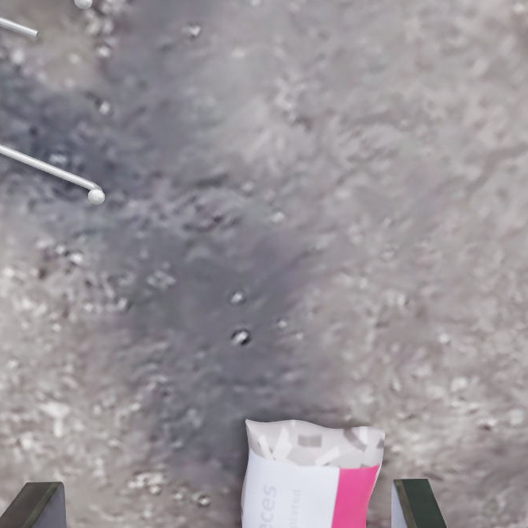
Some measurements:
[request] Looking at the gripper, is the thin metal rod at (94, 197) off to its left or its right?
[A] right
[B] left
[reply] B
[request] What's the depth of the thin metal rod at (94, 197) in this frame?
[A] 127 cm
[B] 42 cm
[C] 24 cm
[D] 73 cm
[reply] C
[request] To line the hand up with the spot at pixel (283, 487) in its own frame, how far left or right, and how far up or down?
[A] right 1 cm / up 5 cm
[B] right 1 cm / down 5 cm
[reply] B
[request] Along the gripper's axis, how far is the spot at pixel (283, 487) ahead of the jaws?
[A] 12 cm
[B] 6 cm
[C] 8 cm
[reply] A
